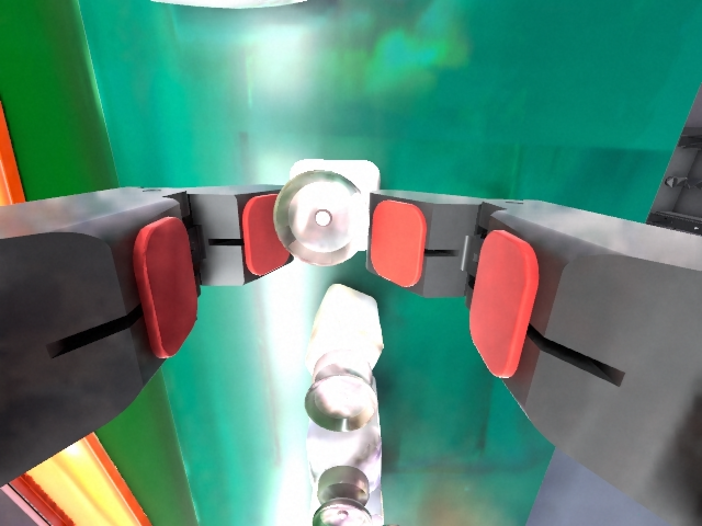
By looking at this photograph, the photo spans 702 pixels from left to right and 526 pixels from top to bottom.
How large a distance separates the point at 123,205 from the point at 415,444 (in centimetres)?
35.1

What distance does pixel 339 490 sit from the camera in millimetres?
207

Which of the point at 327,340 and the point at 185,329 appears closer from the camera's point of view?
the point at 185,329

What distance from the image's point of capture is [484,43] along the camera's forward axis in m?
0.20

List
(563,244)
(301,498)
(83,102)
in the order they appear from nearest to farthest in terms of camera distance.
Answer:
(563,244), (83,102), (301,498)

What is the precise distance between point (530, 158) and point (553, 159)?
17 mm

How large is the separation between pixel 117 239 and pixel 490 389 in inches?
12.91

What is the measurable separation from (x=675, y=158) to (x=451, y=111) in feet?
1.74

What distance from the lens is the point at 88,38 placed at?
7.76 inches

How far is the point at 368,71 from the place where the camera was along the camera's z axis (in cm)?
20.2

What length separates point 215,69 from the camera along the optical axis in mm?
203

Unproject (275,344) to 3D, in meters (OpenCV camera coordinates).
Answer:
(-0.070, 0.076, 0.282)

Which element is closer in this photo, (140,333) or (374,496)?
(140,333)

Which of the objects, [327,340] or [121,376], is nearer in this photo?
[121,376]

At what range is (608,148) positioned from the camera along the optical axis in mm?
218

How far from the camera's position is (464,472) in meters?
0.34

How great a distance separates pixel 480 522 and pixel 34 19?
2.058 feet

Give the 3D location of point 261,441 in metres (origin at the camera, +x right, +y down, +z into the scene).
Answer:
(-0.097, 0.193, 0.327)

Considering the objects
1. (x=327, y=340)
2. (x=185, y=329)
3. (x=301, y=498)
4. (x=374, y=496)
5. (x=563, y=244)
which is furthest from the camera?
(x=301, y=498)

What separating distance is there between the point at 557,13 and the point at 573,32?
0.02 metres

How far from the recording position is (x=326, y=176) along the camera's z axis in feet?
0.40

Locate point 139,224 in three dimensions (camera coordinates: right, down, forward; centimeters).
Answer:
(-4.8, -0.9, 6.8)

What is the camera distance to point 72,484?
344mm
